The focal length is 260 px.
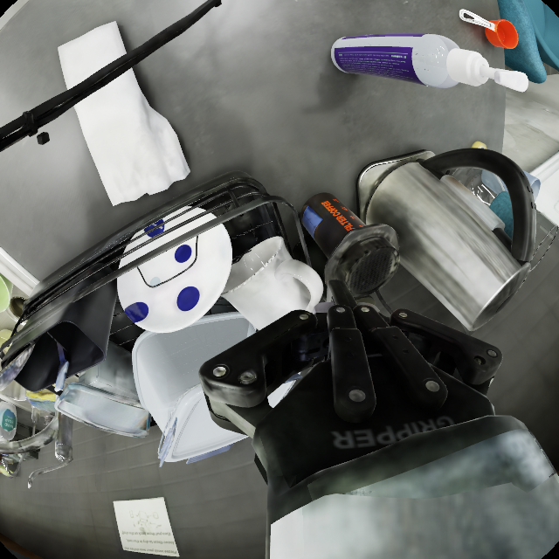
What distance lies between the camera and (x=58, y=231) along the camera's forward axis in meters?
0.25

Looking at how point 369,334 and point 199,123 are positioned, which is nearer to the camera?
point 369,334

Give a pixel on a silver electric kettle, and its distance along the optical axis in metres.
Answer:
(418, 196), 0.293 metres

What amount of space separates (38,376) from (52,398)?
39.3cm

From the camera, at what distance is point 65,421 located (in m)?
0.38

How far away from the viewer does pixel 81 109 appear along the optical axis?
0.17 meters

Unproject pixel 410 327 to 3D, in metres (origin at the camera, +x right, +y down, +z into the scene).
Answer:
(0.060, 0.022, 0.110)

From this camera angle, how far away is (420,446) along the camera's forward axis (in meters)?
0.03

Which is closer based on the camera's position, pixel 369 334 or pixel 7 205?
pixel 369 334

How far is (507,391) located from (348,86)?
0.47 meters

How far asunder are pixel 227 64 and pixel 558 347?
0.60 meters

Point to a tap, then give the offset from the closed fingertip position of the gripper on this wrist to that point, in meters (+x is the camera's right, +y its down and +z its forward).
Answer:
(65, 455), offset (-0.479, 0.355, 0.161)

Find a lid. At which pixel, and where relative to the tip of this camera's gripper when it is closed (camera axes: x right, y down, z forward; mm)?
(197,443), offset (-139, 198, 111)

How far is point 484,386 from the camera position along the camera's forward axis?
0.08m

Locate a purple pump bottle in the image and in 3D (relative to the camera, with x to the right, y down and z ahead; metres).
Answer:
(397, 50), at (0.093, -0.180, 0.137)

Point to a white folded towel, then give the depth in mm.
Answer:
(139, 150), 225 mm

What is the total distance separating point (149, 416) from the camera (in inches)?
13.90

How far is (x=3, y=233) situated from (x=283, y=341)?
0.39 metres

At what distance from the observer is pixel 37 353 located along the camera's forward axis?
0.23 metres

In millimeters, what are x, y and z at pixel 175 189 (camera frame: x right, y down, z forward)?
(-121, -105, 278)

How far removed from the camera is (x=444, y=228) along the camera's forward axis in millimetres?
263

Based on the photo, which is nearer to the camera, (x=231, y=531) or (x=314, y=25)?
(x=314, y=25)

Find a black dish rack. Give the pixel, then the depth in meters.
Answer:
(233, 196), 0.222 meters
